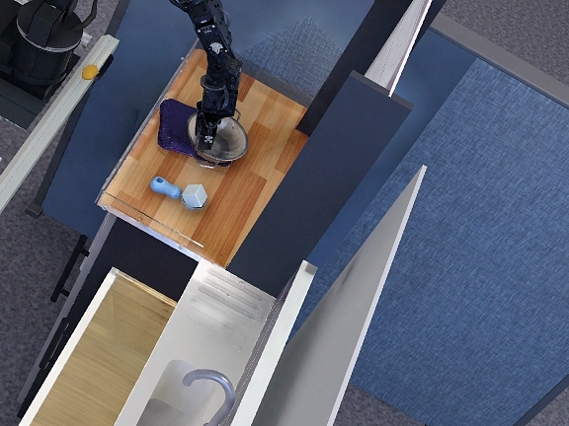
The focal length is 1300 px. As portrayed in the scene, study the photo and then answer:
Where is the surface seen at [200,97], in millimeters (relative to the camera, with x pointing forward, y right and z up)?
(2033, -132, 181)

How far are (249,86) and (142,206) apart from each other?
34.6 cm

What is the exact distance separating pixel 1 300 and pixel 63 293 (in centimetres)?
39.5

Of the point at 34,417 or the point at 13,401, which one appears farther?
the point at 13,401

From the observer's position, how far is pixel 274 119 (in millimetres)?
2070

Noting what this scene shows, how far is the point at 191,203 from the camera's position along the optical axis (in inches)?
73.26

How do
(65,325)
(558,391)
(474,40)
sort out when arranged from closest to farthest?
(65,325)
(474,40)
(558,391)

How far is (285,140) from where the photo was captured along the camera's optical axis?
2051 millimetres

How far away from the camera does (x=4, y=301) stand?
2383 millimetres

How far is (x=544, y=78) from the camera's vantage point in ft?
6.622

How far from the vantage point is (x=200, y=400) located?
5.731 feet

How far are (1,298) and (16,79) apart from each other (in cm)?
63.2

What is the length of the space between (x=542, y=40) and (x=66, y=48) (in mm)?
2062

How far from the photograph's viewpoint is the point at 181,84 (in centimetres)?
203.4

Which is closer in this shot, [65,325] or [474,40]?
[65,325]

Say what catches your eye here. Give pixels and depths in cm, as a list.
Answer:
- grey door (84, 269): 194.6 cm
- cupboard door (61, 362): 177.6 cm

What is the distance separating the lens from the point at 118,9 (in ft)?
7.047

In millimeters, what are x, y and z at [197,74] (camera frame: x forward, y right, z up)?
(2062, -139, 220)
